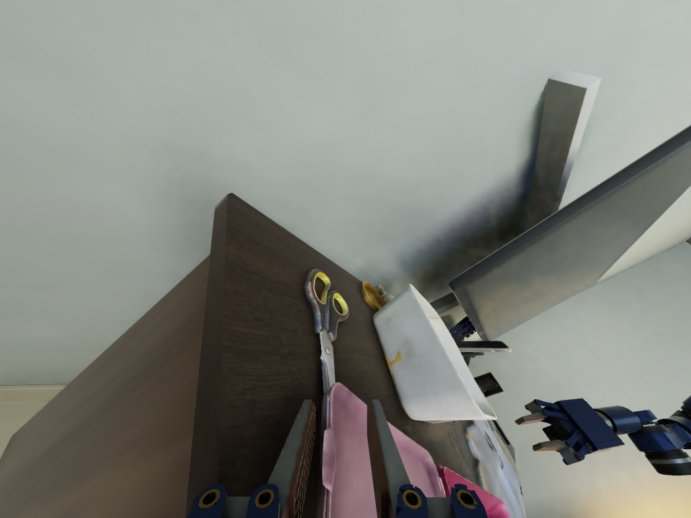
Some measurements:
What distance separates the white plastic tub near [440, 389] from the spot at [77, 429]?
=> 463 millimeters
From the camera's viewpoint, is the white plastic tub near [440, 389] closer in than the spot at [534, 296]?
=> yes
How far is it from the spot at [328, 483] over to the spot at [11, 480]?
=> 623 millimeters
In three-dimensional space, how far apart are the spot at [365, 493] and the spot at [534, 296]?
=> 641 millimeters
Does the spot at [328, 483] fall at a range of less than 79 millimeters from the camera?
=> no
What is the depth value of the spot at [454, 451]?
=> 350 millimeters
